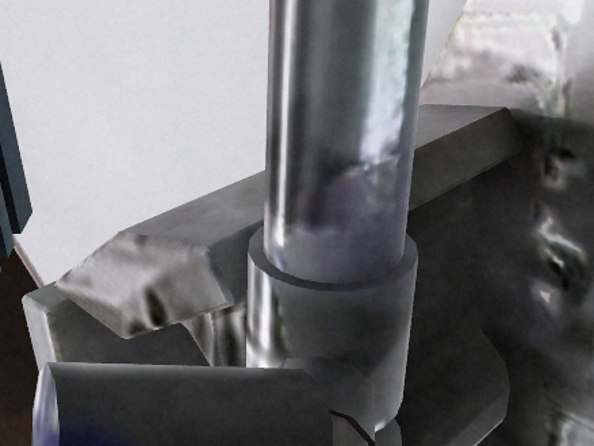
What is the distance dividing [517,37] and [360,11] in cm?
5.7

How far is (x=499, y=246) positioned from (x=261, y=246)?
6.2cm

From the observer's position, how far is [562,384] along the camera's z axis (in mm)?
139

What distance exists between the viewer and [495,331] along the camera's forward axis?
14.5 centimetres

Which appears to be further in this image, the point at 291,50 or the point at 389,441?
the point at 389,441

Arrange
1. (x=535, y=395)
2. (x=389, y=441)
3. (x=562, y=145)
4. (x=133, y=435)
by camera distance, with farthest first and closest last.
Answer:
(x=535, y=395) > (x=562, y=145) > (x=389, y=441) > (x=133, y=435)

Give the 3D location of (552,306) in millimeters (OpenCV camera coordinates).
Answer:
(41, 13, 134)

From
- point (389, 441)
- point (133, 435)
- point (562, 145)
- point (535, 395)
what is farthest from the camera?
point (535, 395)

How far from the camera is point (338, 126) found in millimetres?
75

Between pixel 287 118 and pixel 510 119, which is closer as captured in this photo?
pixel 287 118

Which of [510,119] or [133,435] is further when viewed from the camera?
[510,119]

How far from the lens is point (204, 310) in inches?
3.77

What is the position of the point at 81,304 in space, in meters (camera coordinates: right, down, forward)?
(-0.029, 0.011, 0.115)

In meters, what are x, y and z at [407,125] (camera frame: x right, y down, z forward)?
(0.010, -0.009, 0.077)

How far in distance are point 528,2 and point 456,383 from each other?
0.056 meters

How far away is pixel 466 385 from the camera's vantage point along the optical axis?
0.412 feet

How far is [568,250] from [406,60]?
6.6 cm

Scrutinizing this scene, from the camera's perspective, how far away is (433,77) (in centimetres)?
13.4

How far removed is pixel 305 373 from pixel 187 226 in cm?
2.7

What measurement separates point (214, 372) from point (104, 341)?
0.062 m

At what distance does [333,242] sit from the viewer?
80mm

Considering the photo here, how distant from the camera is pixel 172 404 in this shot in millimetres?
69

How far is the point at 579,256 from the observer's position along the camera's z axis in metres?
0.127
